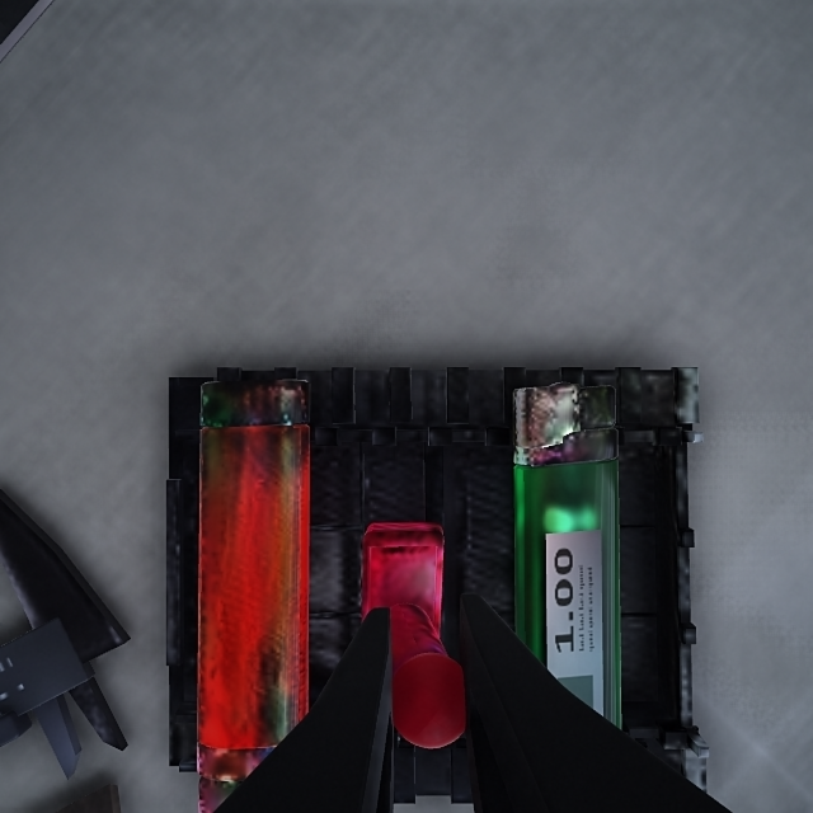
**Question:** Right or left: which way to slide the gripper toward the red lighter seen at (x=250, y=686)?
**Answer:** left

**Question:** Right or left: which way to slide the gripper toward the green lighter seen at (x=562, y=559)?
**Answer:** right

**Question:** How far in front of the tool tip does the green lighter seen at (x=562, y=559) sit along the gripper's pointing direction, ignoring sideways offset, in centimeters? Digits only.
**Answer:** 1.9

